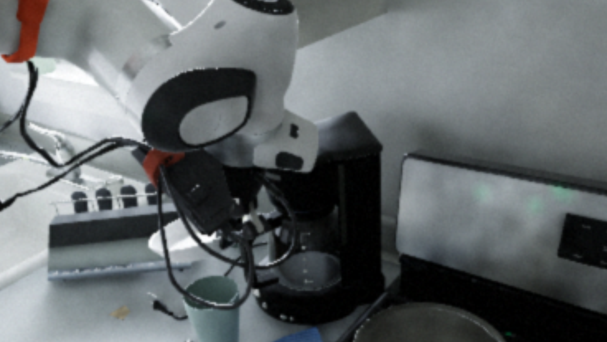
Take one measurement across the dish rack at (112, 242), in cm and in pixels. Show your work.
Physical size ≈ 17.9 cm
Edge pixels: (97, 188), (107, 275)
Apparent size = √((107 - 97)² + (275 - 188)²) = 88 px
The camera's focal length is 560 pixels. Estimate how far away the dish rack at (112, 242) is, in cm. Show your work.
Depth = focal length × physical size / apparent size = 560 × 17.9 / 88 = 113.9 cm
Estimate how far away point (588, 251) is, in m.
0.76
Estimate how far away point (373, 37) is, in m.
0.96
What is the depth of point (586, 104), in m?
0.80
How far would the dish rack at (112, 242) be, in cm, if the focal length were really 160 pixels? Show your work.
Depth = focal length × physical size / apparent size = 160 × 17.9 / 88 = 32.5 cm
